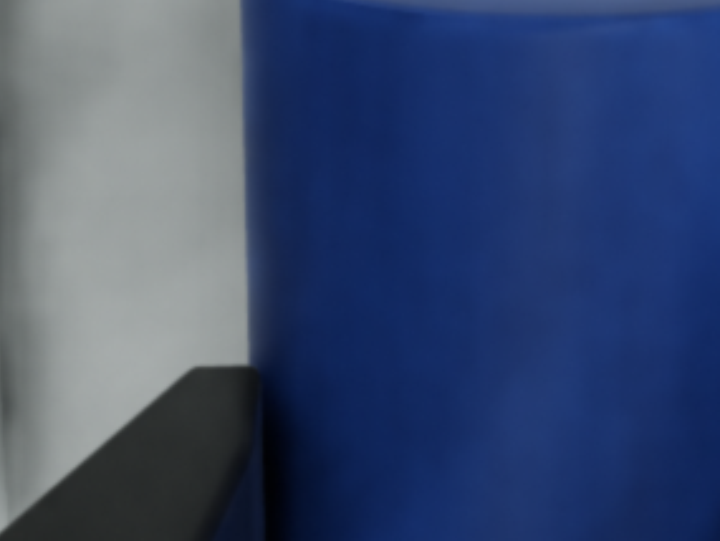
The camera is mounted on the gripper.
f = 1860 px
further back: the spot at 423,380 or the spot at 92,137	the spot at 92,137
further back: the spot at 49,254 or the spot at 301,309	the spot at 49,254
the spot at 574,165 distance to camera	3.6 inches
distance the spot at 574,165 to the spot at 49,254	2.4 inches
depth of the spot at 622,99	3.5 inches
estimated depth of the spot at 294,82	3.8 inches
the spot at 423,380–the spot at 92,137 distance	2.0 inches
